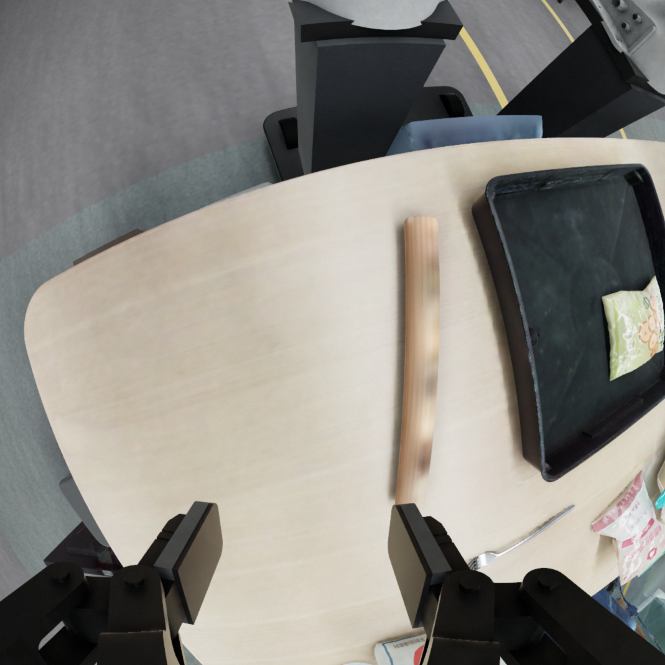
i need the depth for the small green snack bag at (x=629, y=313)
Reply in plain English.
The estimated depth of the small green snack bag at (x=629, y=313) from the camera is 26.6 cm.
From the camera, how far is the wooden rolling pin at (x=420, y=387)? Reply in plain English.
From where the picture was taken, the wooden rolling pin at (x=420, y=387) is about 24.9 cm away.
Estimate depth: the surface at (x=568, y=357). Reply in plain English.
The z-distance from the camera to the surface at (x=568, y=357) is 28.5 cm.
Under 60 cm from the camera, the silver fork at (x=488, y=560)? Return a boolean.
true
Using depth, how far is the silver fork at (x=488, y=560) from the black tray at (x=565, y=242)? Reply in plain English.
Straight-line distance, the silver fork at (x=488, y=560) to the black tray at (x=565, y=242): 34.8 cm.
